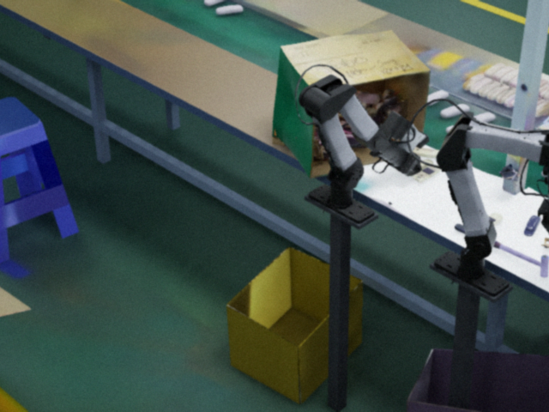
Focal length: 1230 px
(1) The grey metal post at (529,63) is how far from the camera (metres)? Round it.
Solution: Approximately 3.3 m.
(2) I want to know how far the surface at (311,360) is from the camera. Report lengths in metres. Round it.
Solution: Close to 3.8 m.
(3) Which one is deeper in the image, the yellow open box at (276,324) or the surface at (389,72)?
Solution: The yellow open box at (276,324), it's more distant.
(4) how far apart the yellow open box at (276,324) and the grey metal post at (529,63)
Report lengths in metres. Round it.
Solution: Roughly 1.4 m.
